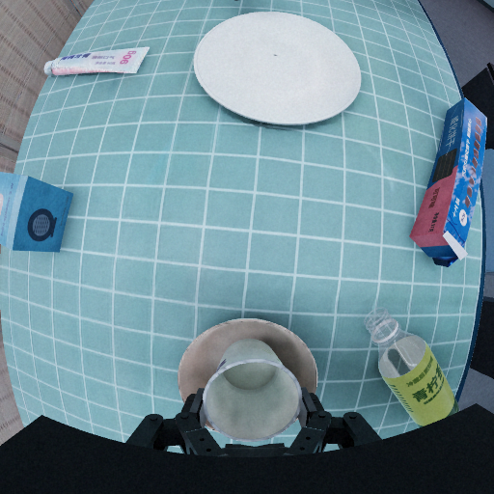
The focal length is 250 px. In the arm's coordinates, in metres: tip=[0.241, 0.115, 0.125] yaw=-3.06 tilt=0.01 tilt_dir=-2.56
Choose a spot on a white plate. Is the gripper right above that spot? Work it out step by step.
White plate: pixel (259, 55)
Going straight down, the gripper lands at: (250, 369)
Gap right in the image ~ 0.014 m
Gap up in the image ~ 0.362 m
Image right, in the arm's axes = (cos(yaw), sin(yaw)) = (cos(-3.06), sin(-3.06)) = (-0.997, -0.082)
Image up, in the arm's axes = (-sin(yaw), cos(yaw)) = (0.082, -0.997)
Move = gap right * image right + gap up * image up = 0.014 * (-0.997, -0.082) + 0.362 * (0.082, -0.997) = (0.016, -0.362) m
Target = tip + move = (0.241, 0.115) + (0.016, -0.362) = (0.257, -0.247) m
Distance to move = sqrt(0.016**2 + (-0.362)**2) = 0.362 m
Lined up (within 0.02 m)? 0.362 >= 0.02, so no
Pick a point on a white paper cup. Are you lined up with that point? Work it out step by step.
White paper cup: pixel (244, 382)
Going straight down, the gripper lands at: (250, 369)
Gap right in the image ~ -0.006 m
Gap up in the image ~ -0.015 m
Image right, in the arm's axes = (cos(yaw), sin(yaw)) = (cos(-3.06), sin(-3.06)) = (-0.997, -0.082)
Image up, in the arm's axes = (-sin(yaw), cos(yaw)) = (0.082, -0.997)
Move = gap right * image right + gap up * image up = -0.006 * (-0.997, -0.082) + (-0.015) * (0.082, -0.997) = (0.005, 0.015) m
Target = tip + move = (0.241, 0.115) + (0.005, 0.015) = (0.246, 0.130) m
Distance to move = sqrt(0.005**2 + 0.015**2) = 0.016 m
Lined up (within 0.02 m)? 0.016 < 0.02, so yes
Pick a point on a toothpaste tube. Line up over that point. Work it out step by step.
Toothpaste tube: pixel (120, 59)
Going straight down, the gripper lands at: (250, 369)
Gap right in the image ~ -0.176 m
Gap up in the image ~ 0.378 m
Image right, in the arm's axes = (cos(yaw), sin(yaw)) = (cos(-3.06), sin(-3.06)) = (-0.997, -0.082)
Image up, in the arm's axes = (-sin(yaw), cos(yaw)) = (0.082, -0.997)
Move = gap right * image right + gap up * image up = -0.176 * (-0.997, -0.082) + 0.378 * (0.082, -0.997) = (0.206, -0.362) m
Target = tip + move = (0.241, 0.115) + (0.206, -0.362) = (0.447, -0.247) m
Distance to move = sqrt(0.206**2 + (-0.362)**2) = 0.417 m
Lined up already (within 0.02 m)? 0.417 >= 0.02, so no
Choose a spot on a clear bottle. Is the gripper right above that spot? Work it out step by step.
Clear bottle: pixel (421, 385)
Going straight down, the gripper lands at: (250, 369)
Gap right in the image ~ 0.168 m
Gap up in the image ~ -0.020 m
Image right, in the arm's axes = (cos(yaw), sin(yaw)) = (cos(-3.06), sin(-3.06)) = (-0.997, -0.082)
Image up, in the arm's axes = (-sin(yaw), cos(yaw)) = (0.082, -0.997)
Move = gap right * image right + gap up * image up = 0.168 * (-0.997, -0.082) + (-0.020) * (0.082, -0.997) = (-0.169, 0.006) m
Target = tip + move = (0.241, 0.115) + (-0.169, 0.006) = (0.072, 0.121) m
Distance to move = sqrt((-0.169)**2 + 0.006**2) = 0.169 m
Lined up (within 0.02 m)? 0.169 >= 0.02, so no
